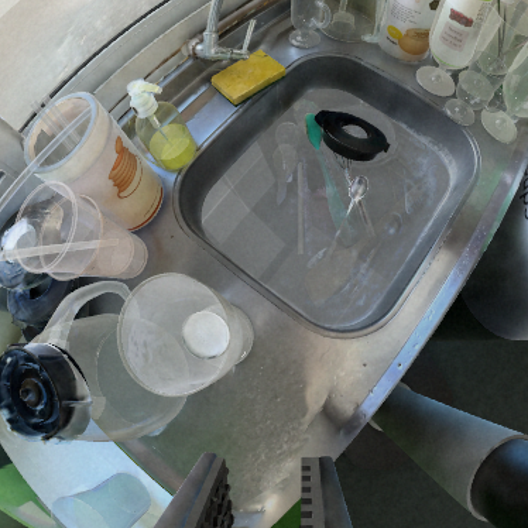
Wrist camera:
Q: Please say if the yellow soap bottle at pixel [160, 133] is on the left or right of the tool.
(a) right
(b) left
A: b
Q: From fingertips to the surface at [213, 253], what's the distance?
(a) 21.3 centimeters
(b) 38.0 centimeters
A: b
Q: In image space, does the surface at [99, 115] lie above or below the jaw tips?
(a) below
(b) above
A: b
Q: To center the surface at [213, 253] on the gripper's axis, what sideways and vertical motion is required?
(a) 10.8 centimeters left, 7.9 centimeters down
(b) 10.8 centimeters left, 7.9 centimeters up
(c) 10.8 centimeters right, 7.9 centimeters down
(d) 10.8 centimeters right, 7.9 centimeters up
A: b
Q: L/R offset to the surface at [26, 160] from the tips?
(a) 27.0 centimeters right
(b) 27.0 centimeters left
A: b
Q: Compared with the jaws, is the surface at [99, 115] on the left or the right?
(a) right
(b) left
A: b
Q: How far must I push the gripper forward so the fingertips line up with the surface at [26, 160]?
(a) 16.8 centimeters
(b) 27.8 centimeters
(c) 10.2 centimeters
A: a
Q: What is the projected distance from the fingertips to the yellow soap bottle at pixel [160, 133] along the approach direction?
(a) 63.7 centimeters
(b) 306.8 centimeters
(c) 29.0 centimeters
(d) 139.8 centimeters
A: c
